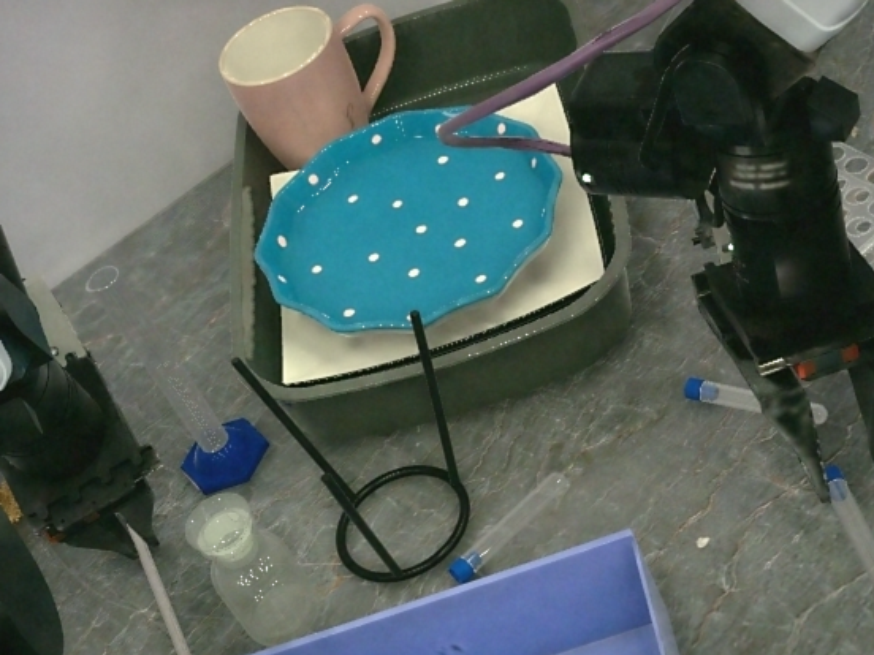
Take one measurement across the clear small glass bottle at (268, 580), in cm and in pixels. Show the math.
True span: about 4.4 cm
Opposite edges: (229, 608), (296, 561)
Span in the image = sqrt((296 - 229)^2 + (608 - 561)^2) = 82 px
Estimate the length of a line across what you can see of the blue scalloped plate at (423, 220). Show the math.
True span: about 19.4 cm
Opposite edges: (270, 284), (553, 158)
Span in the image = sqrt((553 - 270)^2 + (284 - 158)^2) = 310 px
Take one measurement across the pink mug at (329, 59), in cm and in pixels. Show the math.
True span: about 12.1 cm
Opposite edges: (243, 116), (389, 21)
Span in the image = sqrt((389 - 243)^2 + (116 - 21)^2) = 174 px
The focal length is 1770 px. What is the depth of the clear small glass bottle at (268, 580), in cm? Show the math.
Depth = focal length * true span / span in the image = 1770 * 4.4 / 82 = 95.0 cm
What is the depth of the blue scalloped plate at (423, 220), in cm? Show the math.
Depth = focal length * true span / span in the image = 1770 * 19.4 / 310 = 110.8 cm
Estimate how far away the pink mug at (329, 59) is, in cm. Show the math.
Depth = focal length * true span / span in the image = 1770 * 12.1 / 174 = 123.1 cm
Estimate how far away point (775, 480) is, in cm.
96.7
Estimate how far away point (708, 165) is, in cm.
86.2
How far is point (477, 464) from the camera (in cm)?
104.5
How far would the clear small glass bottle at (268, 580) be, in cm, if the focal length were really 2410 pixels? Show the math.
Depth = focal length * true span / span in the image = 2410 * 4.4 / 82 = 129.3 cm
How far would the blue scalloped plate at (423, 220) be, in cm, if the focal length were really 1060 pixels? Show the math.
Depth = focal length * true span / span in the image = 1060 * 19.4 / 310 = 66.3 cm
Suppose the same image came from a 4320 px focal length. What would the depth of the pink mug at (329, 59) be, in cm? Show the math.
Depth = focal length * true span / span in the image = 4320 * 12.1 / 174 = 300.4 cm
